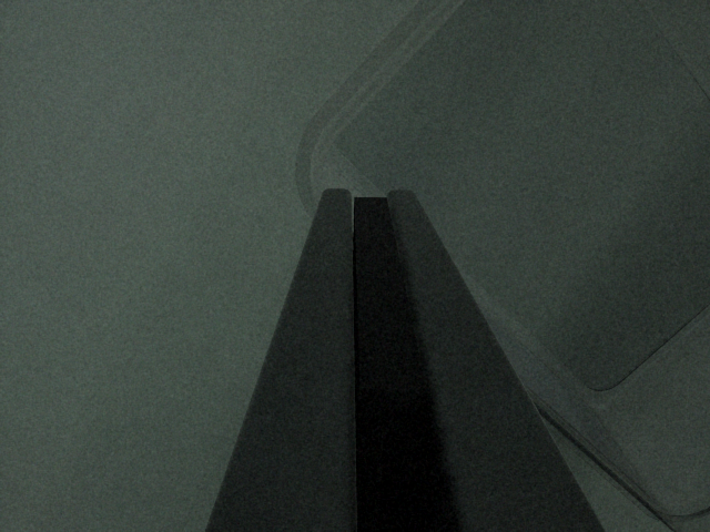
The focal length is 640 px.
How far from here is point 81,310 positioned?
0.737 feet

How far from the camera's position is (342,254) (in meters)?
0.067

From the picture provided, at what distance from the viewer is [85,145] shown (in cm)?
20.5

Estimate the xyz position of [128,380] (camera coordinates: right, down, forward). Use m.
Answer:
(-0.084, 0.043, 0.237)

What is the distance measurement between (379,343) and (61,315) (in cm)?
20.3

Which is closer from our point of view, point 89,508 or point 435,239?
point 435,239

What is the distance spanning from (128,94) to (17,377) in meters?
0.111

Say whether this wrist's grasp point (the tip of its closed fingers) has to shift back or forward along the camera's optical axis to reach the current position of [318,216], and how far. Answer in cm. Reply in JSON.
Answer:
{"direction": "back", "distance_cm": 1.8}

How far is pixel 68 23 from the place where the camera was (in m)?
0.191

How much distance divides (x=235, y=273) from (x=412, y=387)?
18.9 cm

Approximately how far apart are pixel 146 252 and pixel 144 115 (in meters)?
0.046

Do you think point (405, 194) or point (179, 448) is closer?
point (405, 194)

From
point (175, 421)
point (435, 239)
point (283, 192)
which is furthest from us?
point (175, 421)

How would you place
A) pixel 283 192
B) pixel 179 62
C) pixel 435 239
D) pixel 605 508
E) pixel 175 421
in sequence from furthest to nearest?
pixel 605 508, pixel 175 421, pixel 283 192, pixel 179 62, pixel 435 239

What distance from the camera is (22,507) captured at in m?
0.251

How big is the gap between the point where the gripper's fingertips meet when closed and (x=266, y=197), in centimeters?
12.9

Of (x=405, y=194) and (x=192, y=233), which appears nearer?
(x=405, y=194)

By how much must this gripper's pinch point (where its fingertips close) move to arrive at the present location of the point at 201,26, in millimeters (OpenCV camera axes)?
(-49, -77, 100)

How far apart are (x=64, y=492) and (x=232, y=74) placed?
17.4 centimetres

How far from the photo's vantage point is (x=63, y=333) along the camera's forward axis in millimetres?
227

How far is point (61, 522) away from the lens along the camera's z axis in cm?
25.6

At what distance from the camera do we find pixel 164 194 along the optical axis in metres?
0.214

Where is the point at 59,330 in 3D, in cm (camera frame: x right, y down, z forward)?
(-10.5, 2.3, 22.6)

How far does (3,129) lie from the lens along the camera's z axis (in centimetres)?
19.9

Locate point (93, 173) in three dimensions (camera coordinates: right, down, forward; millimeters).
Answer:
(-85, -30, 208)

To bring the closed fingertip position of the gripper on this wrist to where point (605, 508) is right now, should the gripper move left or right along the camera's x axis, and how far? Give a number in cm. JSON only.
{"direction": "right", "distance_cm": 11.5}

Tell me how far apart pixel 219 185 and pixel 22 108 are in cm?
6.4
